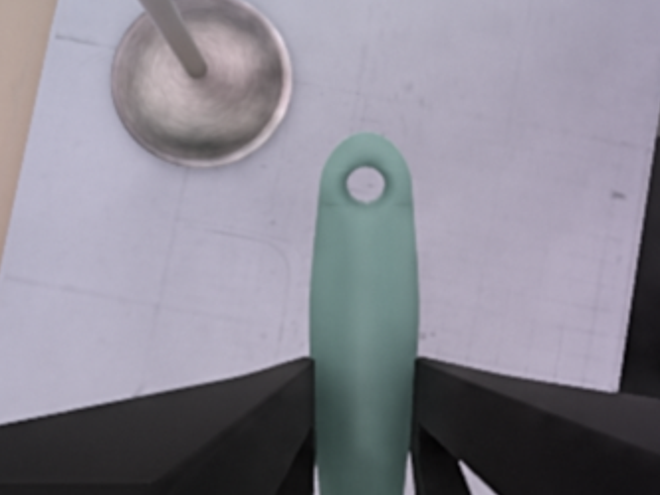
More than 10 cm between the camera and the green handled cream spatula seen at [363, 369]?
[A] Yes
[B] No
[B] No
Guess how far the metal utensil stand seen at [220, 84] is from the lens.
[A] 11.7 cm
[B] 41.5 cm
[C] 22.0 cm
[D] 6.2 cm
[B] 41.5 cm
Distance from the green handled cream spatula seen at [363, 369] to the metal utensil stand seen at [220, 84]?
[A] 37.2 cm
[B] 79.2 cm
[A] 37.2 cm
Depth of point [50, 139] from the viewer?
[A] 19.8 cm
[B] 43.3 cm
[B] 43.3 cm
Which is the closer of the two, point [228, 6] or point [331, 402]?
[A] point [331, 402]
[B] point [228, 6]
[A] point [331, 402]
please estimate depth for point [139, 353]
[A] 66.4 cm
[B] 41.5 cm
[B] 41.5 cm
Could you estimate how far point [411, 353] is from the camera?
[A] 8.6 cm
[B] 4.6 cm
[A] 8.6 cm
